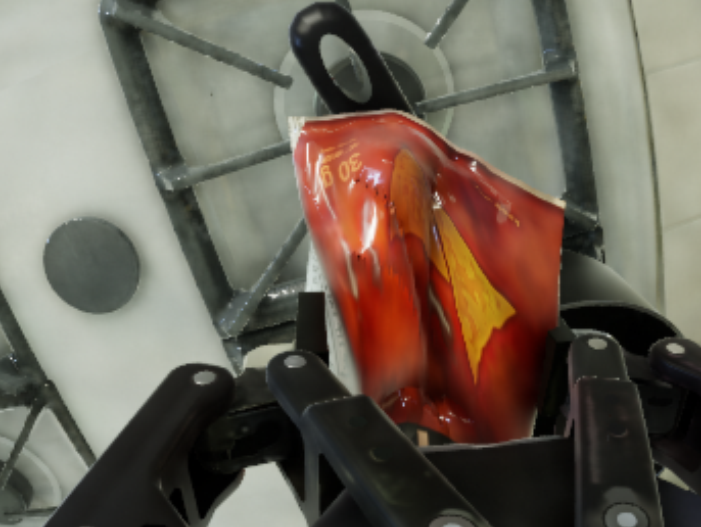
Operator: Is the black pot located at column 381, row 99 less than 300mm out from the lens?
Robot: Yes
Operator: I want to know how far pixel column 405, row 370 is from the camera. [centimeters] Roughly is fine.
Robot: Approximately 14cm
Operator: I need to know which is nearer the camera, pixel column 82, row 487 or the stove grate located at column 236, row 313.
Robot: Pixel column 82, row 487
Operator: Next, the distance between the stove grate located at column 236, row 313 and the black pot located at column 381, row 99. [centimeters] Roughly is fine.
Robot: Approximately 21cm
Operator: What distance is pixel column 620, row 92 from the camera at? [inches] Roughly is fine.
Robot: Approximately 14in
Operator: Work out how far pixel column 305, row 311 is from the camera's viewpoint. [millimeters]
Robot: Approximately 151mm
